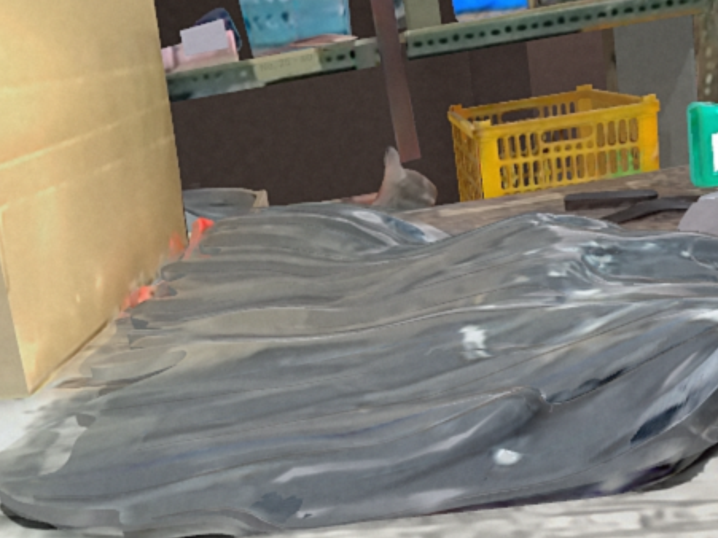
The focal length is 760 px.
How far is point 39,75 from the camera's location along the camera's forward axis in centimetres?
72.9

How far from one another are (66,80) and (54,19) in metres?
0.06

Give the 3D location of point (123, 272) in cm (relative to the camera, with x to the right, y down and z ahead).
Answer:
(-28.9, 0.5, 91.4)

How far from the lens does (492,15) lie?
3.728ft

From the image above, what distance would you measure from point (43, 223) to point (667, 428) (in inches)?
22.56

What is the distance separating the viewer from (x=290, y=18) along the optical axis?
1.24m

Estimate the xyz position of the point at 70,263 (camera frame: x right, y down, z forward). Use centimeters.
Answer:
(-30.1, -0.6, 77.7)

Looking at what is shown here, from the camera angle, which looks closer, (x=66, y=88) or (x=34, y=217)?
(x=34, y=217)

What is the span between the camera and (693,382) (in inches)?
17.75

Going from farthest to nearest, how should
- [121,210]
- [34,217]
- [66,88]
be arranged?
1. [121,210]
2. [66,88]
3. [34,217]

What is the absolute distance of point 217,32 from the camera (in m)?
1.15

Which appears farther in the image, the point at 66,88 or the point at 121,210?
the point at 121,210

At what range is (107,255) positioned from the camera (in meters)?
0.87

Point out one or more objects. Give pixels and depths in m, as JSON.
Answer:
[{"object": "yellow plastic crate", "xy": [472, 158], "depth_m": 1.355}]

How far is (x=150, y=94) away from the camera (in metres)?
1.05

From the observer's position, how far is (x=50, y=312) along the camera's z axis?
2.387ft

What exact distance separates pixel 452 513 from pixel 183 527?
154 millimetres

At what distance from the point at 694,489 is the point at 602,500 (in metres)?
0.05
